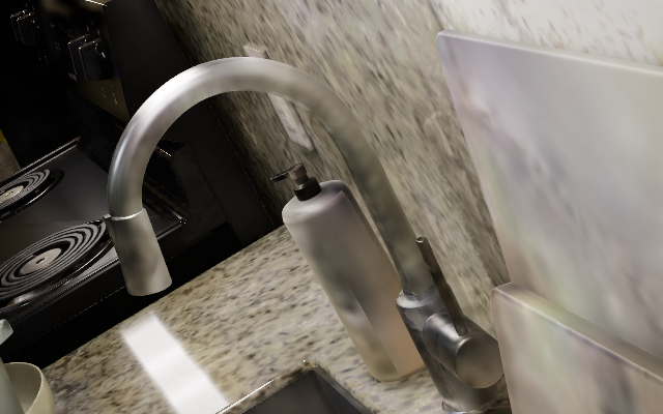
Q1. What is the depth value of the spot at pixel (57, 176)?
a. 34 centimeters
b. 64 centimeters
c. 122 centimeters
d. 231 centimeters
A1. d

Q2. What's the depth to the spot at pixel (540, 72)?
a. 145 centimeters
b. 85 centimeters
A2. b

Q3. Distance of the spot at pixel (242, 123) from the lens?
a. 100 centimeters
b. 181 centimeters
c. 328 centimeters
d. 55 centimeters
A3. b

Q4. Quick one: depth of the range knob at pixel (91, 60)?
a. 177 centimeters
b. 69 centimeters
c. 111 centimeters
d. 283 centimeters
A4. a

